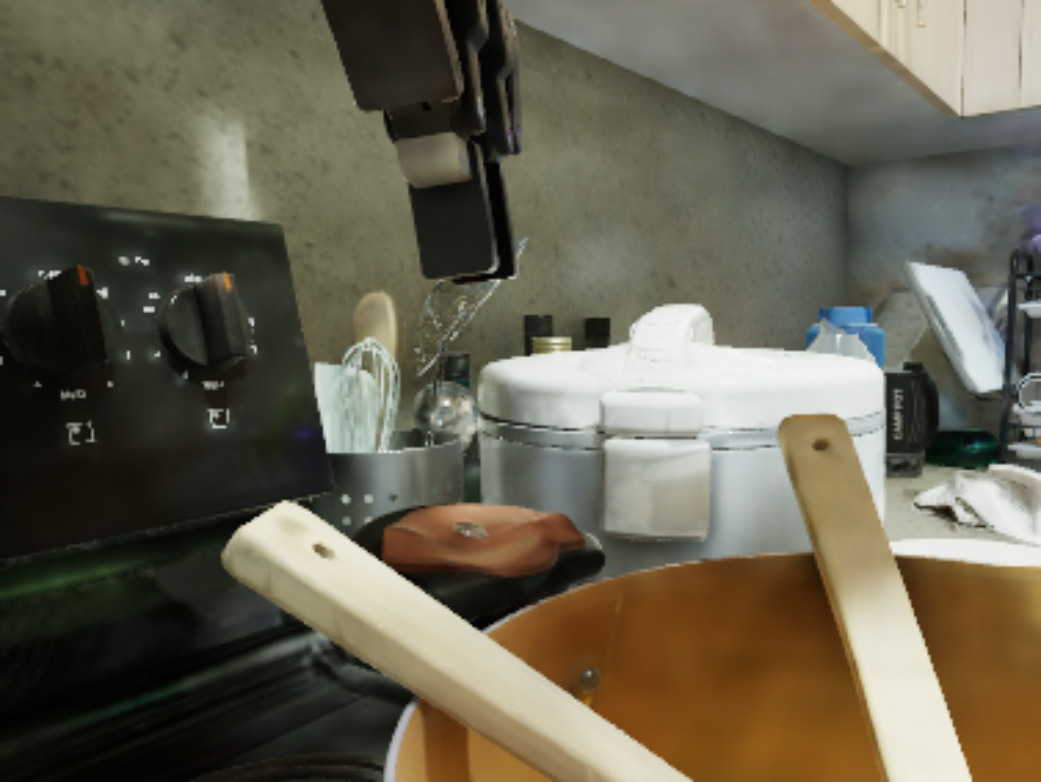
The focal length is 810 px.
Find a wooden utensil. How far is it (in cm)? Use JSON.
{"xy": [393, 625], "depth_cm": 17.4}
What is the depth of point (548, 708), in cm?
18.5
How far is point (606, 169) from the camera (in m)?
1.005
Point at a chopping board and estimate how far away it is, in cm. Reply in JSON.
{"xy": [948, 294], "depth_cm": 141.0}
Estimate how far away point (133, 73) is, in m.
0.552
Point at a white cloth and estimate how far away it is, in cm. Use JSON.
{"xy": [995, 490], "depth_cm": 99.7}
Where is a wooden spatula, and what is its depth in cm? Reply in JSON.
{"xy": [871, 612], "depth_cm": 25.2}
